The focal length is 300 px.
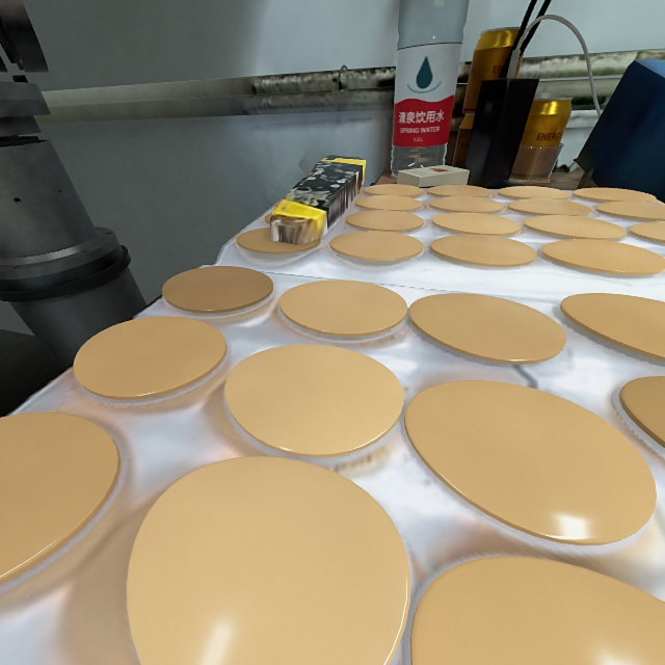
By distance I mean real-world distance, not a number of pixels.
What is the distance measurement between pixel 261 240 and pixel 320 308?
7.8 centimetres

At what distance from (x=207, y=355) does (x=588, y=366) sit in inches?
4.54

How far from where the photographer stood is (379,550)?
0.171ft

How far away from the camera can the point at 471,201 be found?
214 mm

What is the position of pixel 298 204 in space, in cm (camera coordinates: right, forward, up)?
(-1.9, 17.4, 7.4)

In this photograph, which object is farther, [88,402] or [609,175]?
[609,175]

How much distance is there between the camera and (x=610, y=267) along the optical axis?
130 millimetres

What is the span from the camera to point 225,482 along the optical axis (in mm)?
62

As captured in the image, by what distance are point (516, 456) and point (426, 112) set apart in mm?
524

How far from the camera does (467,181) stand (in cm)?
45.7

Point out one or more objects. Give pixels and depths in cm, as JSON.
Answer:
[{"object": "tan lens", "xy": [281, 407], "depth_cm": 7.6}, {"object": "clear water bottle", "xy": [420, 139], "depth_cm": 46.4}]

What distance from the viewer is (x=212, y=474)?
6.3cm

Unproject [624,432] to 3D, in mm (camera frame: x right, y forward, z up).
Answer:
(70, 72, -24)

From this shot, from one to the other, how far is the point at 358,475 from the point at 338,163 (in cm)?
23.4

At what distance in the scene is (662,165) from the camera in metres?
0.246

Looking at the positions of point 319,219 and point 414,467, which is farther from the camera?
point 319,219

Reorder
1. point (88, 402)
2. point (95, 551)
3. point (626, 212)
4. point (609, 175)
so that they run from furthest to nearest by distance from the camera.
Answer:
point (609, 175)
point (626, 212)
point (88, 402)
point (95, 551)

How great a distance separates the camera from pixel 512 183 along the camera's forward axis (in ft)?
1.224
